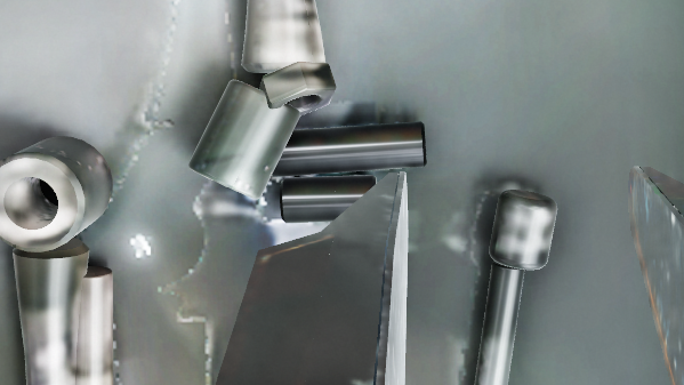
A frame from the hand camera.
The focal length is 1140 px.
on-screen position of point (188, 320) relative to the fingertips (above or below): below
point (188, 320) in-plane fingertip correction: left 6.1 cm / down 6.3 cm
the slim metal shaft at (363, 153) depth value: 22.0 cm
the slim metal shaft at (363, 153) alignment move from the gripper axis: left 2.4 cm / down 2.7 cm
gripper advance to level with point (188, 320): 8.2 cm
